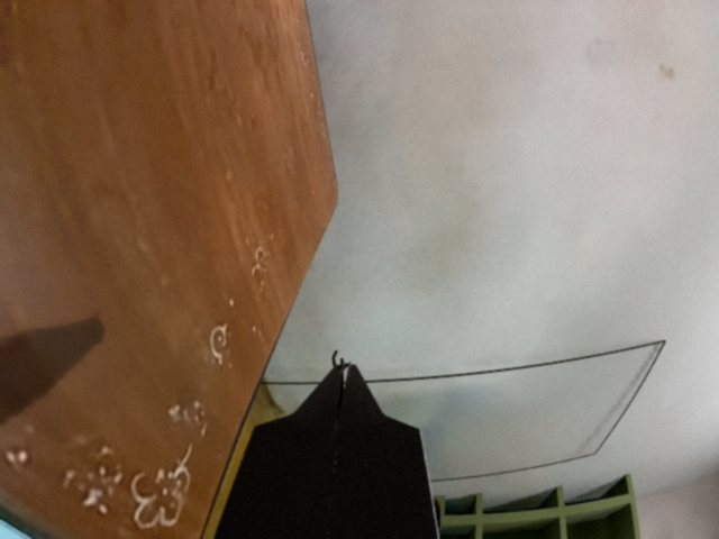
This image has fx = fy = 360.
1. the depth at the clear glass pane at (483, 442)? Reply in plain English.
The clear glass pane at (483, 442) appears at a camera distance of 0.783 m.
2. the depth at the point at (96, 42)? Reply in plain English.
The point at (96, 42) appears at a camera distance of 0.086 m.
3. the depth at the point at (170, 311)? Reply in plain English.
The point at (170, 311) appears at a camera distance of 0.140 m.
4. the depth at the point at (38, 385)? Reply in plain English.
The point at (38, 385) appears at a camera distance of 0.072 m.
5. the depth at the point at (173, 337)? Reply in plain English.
The point at (173, 337) appears at a camera distance of 0.141 m.
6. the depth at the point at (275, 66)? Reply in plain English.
The point at (275, 66) appears at a camera distance of 0.246 m.
